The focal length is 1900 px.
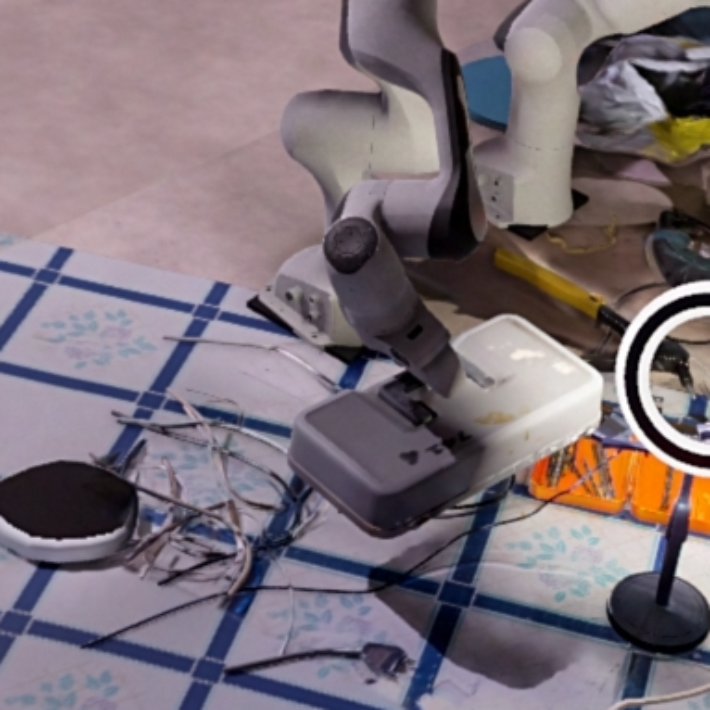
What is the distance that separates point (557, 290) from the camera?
2956mm

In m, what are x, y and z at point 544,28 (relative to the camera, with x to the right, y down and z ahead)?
(0.285, -0.493, 2.853)

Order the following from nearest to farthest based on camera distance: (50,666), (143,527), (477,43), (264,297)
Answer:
1. (50,666)
2. (143,527)
3. (264,297)
4. (477,43)

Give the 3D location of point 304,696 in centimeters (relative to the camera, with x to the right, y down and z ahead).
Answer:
(-5.9, 40.7, 228.6)

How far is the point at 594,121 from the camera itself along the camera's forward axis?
10.547ft

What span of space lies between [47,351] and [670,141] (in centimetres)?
111.3

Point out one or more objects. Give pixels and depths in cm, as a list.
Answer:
- ring lamp [662,610]: 240.5 cm
- grey rounded box [388,429]: 235.9 cm

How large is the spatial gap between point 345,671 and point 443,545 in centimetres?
23.7

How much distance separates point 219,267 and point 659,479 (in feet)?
2.555

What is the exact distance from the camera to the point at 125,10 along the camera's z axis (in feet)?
11.851

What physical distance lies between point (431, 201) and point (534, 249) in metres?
0.825

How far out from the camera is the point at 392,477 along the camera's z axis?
2290 mm

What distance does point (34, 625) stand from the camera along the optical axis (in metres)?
2.348

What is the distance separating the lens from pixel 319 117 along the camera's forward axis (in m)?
2.613

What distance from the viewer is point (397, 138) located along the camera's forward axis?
2615 mm

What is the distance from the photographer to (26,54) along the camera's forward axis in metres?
3.451

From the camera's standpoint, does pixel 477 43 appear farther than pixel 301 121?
Yes

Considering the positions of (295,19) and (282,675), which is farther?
(295,19)
